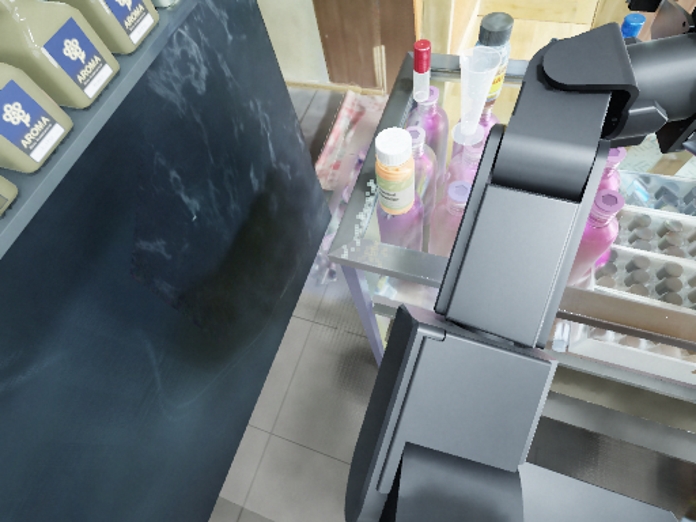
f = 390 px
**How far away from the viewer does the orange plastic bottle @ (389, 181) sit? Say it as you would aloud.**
forty-seven centimetres

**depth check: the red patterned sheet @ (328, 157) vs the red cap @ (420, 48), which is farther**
the red patterned sheet

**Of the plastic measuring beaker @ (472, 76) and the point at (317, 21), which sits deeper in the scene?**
the point at (317, 21)

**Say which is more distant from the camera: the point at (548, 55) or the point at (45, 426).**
the point at (45, 426)

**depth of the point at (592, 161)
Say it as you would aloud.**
twenty-five centimetres

